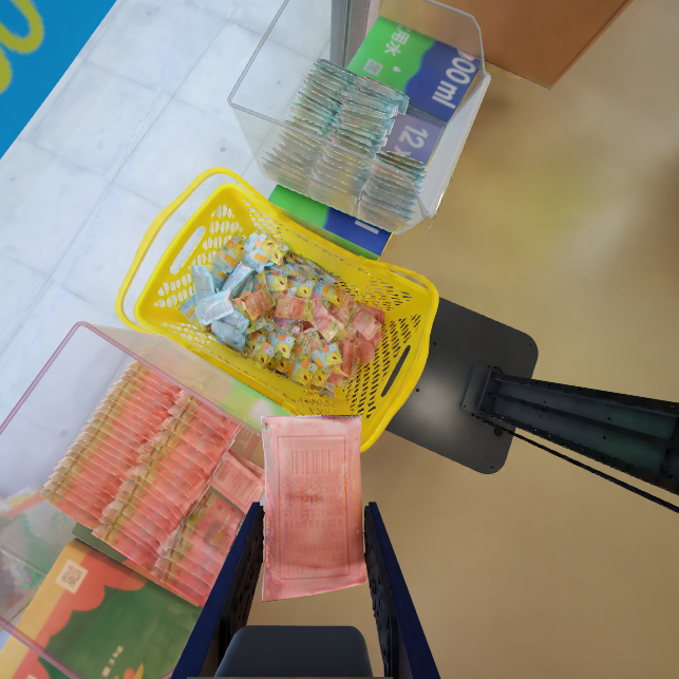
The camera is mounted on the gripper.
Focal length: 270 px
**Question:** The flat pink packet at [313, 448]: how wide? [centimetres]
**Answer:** around 5 cm

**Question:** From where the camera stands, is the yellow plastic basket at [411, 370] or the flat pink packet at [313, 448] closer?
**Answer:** the flat pink packet

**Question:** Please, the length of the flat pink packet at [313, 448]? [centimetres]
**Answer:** around 8 cm

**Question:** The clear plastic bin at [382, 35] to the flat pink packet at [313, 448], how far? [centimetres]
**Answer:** around 55 cm

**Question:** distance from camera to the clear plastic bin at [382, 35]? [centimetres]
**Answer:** around 40 cm

